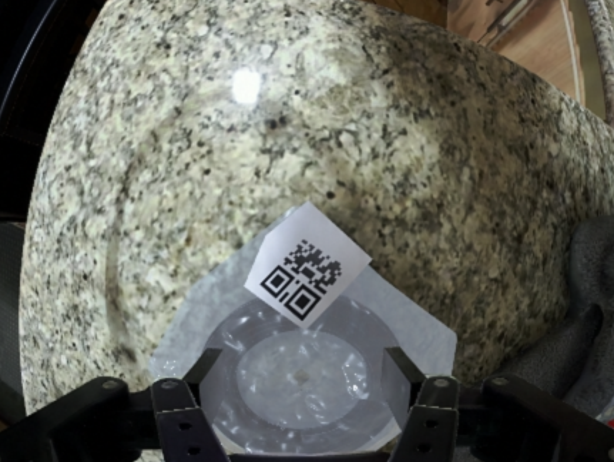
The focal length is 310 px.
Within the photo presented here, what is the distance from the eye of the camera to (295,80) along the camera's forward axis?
197 millimetres

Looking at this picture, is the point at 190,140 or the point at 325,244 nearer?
the point at 325,244

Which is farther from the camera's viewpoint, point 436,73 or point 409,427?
point 436,73

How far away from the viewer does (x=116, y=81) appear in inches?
7.59

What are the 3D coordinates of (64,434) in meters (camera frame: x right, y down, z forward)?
(-0.056, 0.048, 0.046)

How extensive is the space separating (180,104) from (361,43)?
138mm

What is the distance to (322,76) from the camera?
197 millimetres

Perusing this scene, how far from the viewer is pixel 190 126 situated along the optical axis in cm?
19.5

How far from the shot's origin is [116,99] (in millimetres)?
193

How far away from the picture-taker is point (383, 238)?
19.8cm

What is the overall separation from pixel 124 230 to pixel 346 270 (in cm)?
15.3

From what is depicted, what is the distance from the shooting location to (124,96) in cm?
19.3

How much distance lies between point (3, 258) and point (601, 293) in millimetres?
1916

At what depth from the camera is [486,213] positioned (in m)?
0.200

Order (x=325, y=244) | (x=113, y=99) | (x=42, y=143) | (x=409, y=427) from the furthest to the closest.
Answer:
(x=42, y=143) > (x=113, y=99) > (x=325, y=244) > (x=409, y=427)

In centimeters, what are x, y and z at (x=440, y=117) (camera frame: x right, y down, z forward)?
(9.6, -8.1, 20.0)

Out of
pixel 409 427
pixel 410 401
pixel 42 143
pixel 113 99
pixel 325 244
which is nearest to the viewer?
pixel 409 427

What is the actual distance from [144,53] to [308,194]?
0.566 feet

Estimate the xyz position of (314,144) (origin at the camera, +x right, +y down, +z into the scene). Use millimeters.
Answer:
(5, -56, 197)

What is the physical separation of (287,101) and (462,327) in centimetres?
20.0

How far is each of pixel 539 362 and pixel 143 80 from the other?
368mm

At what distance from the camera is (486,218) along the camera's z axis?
0.200 m

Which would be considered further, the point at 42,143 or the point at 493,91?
the point at 42,143
